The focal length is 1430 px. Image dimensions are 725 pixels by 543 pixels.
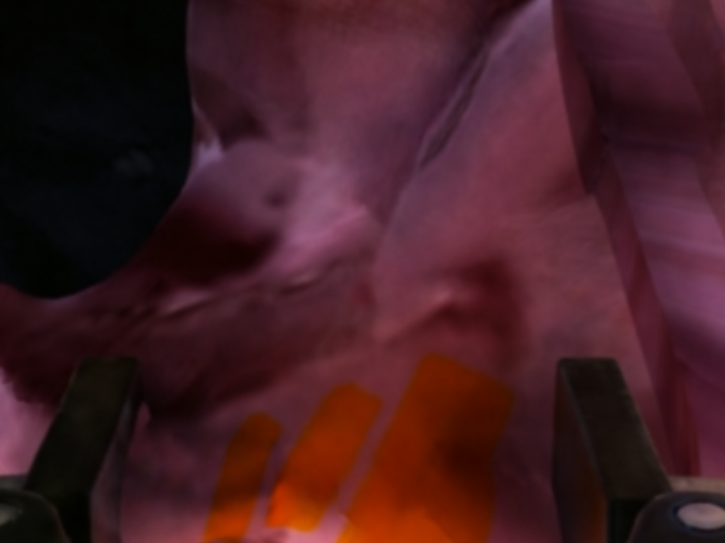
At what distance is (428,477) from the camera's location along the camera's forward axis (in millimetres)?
180

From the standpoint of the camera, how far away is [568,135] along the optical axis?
18.6 cm

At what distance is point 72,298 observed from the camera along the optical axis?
0.190 metres

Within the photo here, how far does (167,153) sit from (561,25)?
0.081 m

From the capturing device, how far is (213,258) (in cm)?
19.3

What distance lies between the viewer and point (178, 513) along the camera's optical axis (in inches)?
6.22

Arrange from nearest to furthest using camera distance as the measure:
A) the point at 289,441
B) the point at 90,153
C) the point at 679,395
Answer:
the point at 289,441 → the point at 679,395 → the point at 90,153

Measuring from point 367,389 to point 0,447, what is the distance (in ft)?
0.152

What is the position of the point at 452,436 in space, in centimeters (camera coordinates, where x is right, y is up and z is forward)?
(1.1, -2.1, 18.2)

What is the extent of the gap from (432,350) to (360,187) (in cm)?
2.8

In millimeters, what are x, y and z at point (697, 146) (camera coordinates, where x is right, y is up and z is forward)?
(44, 17, 190)

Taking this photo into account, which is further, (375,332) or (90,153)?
(90,153)

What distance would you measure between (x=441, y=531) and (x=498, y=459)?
0.039ft

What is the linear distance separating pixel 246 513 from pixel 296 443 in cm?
1.4

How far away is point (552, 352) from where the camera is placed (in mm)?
186

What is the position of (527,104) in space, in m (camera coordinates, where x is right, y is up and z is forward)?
(0.021, 0.022, 0.185)

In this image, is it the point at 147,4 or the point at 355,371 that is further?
the point at 147,4

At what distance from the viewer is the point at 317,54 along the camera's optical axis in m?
0.211

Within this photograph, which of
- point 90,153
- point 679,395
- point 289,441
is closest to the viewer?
point 289,441

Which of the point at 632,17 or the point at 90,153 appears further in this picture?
the point at 90,153

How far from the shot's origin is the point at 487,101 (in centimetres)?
18.7

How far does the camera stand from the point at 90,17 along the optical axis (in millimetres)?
248

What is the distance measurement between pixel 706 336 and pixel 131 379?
0.081m
